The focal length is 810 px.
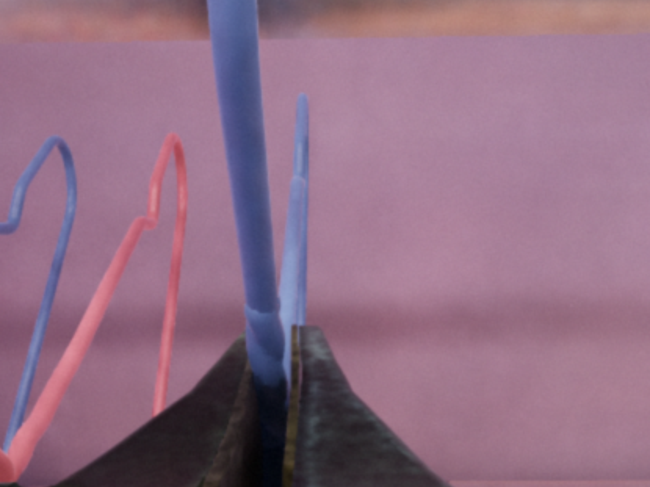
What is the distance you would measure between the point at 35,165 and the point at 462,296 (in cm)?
31.1

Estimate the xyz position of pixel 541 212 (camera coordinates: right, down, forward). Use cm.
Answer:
(13.1, -1.9, 49.1)

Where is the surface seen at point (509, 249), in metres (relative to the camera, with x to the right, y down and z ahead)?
(0.116, 0.004, 0.510)

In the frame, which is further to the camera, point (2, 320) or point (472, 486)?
point (472, 486)

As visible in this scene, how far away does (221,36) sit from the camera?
0.234ft

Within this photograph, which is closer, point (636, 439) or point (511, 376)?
point (511, 376)

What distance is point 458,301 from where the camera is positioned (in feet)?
1.772

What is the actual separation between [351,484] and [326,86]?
0.374 m

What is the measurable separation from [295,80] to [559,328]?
0.854 feet

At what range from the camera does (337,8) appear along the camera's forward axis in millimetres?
89

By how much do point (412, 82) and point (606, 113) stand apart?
10.9cm

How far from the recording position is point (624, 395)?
605 millimetres

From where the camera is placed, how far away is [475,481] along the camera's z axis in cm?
67.5

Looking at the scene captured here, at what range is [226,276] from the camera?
52.5cm

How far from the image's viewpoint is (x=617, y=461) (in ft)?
2.166

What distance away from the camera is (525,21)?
0.301 ft

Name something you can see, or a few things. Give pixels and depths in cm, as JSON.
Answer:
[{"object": "blue hanger", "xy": [226, 28], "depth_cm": 7.1}]

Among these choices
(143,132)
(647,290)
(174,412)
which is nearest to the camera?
(174,412)
